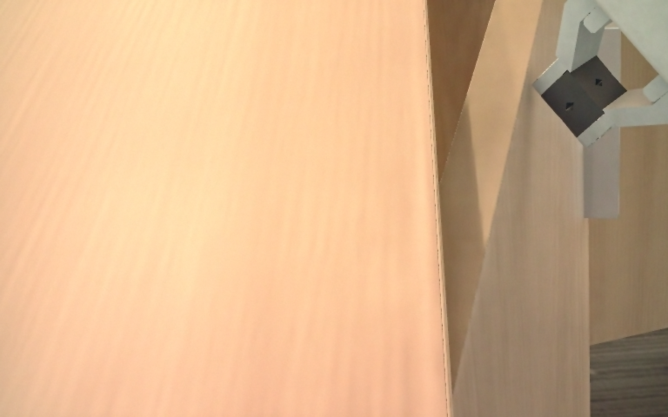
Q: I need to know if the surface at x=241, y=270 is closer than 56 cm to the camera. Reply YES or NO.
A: YES
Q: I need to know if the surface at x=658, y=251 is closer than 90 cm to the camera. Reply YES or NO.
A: NO
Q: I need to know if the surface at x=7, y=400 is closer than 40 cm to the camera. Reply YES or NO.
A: YES
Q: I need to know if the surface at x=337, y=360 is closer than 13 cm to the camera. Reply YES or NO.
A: NO
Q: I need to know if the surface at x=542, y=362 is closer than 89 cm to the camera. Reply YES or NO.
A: YES
